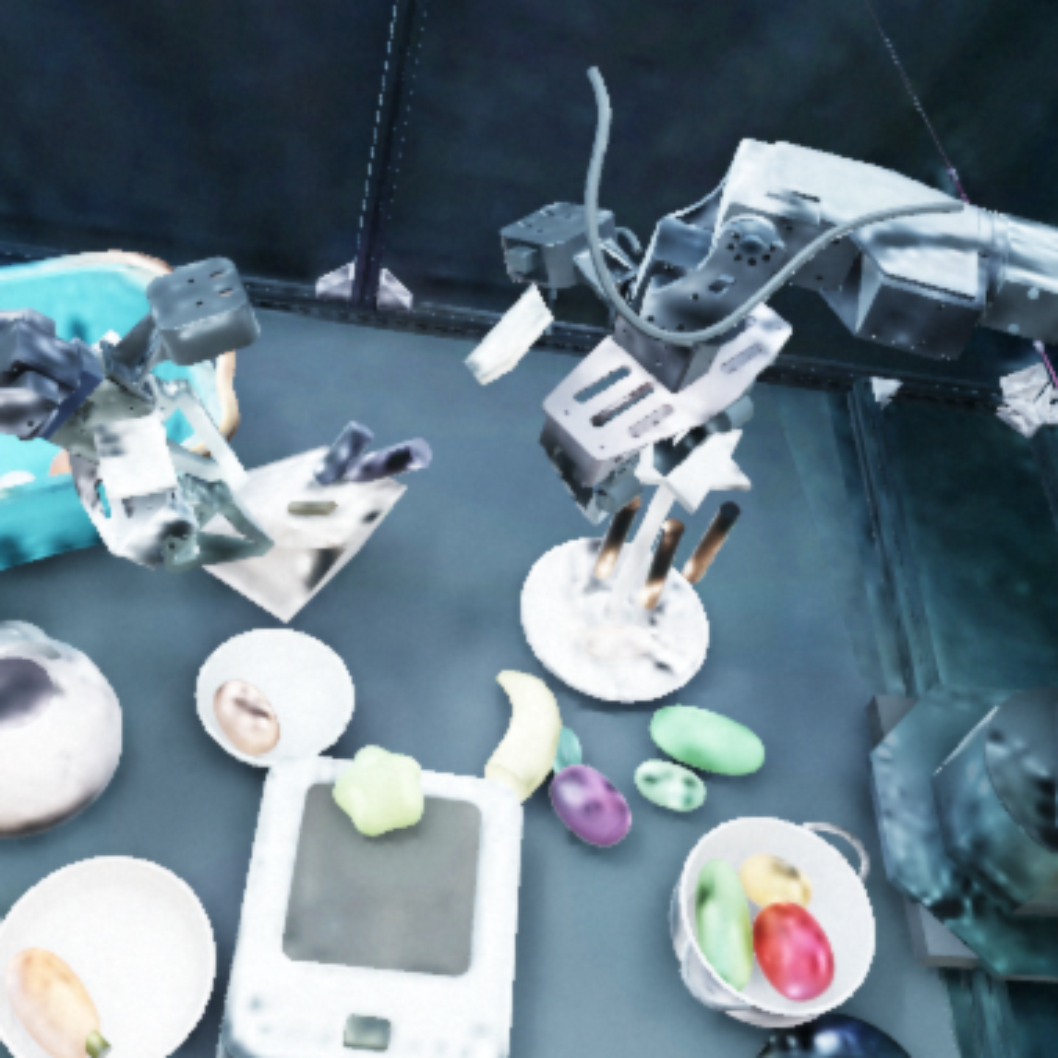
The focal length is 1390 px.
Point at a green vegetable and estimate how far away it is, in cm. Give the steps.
Pixel: (743, 754)
Endpoints: (653, 719), (761, 762)
Size in pixels = sqrt((761 - 653)**2 + (762 - 719)**2) = 116 px
Physical size ~ 7.7 cm
Distance from the camera = focal length * physical size / size in pixels = 1390 * 7.7 / 116 = 92.3 cm
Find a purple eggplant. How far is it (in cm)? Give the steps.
Pixel: (599, 812)
Endpoints: (553, 759), (618, 841)
Size in pixels = sqrt((618 - 553)**2 + (841 - 759)**2) = 105 px
Physical size ~ 6.8 cm
Distance from the camera = focal length * physical size / size in pixels = 1390 * 6.8 / 105 = 90.0 cm
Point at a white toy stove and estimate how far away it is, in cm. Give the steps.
Pixel: (422, 965)
Endpoints: (241, 917), (514, 952)
Size in pixels = sqrt((514 - 241)**2 + (952 - 917)**2) = 275 px
Physical size ~ 15.6 cm
Distance from the camera = focal length * physical size / size in pixels = 1390 * 15.6 / 275 = 78.9 cm
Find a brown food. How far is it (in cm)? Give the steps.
Pixel: (234, 713)
Endpoints: (216, 687), (276, 747)
Size in pixels = sqrt((276 - 216)**2 + (747 - 687)**2) = 85 px
Physical size ~ 5.5 cm
Distance from the camera = focal length * physical size / size in pixels = 1390 * 5.5 / 85 = 89.9 cm
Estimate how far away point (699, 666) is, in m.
0.98
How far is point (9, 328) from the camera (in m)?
0.67
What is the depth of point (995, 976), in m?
0.86
